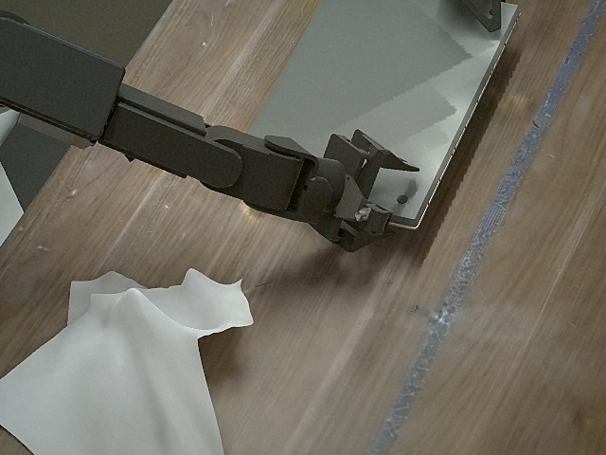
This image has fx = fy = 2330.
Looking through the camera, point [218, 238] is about 8.5 ft away.
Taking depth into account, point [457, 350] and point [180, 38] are 1.8 ft apart.
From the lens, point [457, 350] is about 8.2 ft away.
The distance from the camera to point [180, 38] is 9.1 ft.
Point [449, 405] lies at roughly 8.1 ft from the camera.
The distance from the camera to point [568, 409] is 8.1 ft.
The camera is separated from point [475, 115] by 8.9 ft.
